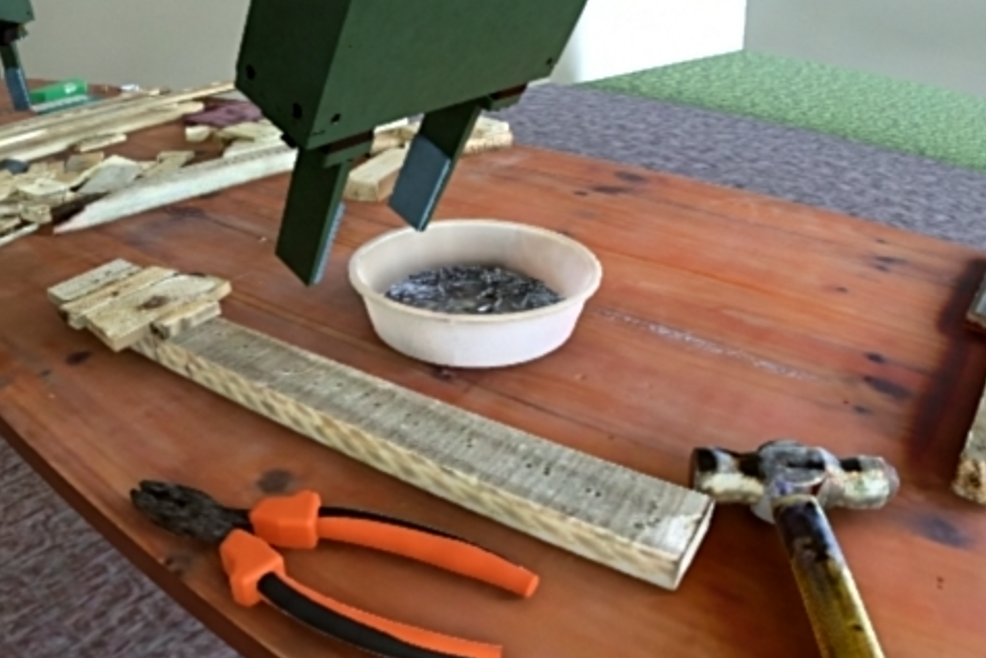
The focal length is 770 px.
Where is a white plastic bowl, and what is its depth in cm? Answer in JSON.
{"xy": [538, 257], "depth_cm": 59.0}
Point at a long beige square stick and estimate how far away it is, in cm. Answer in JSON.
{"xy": [982, 466], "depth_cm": 33.2}
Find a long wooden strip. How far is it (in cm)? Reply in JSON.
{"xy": [511, 468], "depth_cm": 36.2}
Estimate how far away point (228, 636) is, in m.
0.311
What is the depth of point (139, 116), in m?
1.137
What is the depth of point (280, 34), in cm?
23.2
